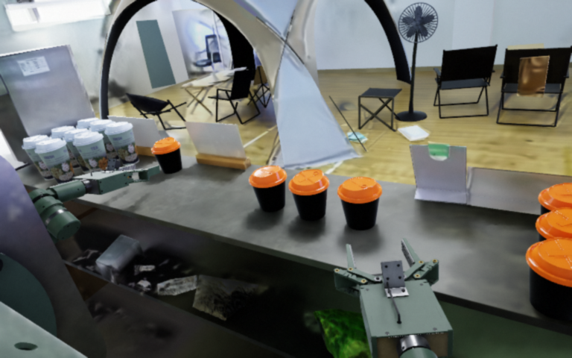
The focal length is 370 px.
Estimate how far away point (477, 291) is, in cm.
59.8
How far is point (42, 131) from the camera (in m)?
1.33
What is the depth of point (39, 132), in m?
1.32
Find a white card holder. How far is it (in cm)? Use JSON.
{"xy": [445, 175], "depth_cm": 83.1}
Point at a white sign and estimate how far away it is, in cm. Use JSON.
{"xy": [224, 137], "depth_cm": 113.9}
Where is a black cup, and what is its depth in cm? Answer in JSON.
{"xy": [173, 158], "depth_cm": 117.5}
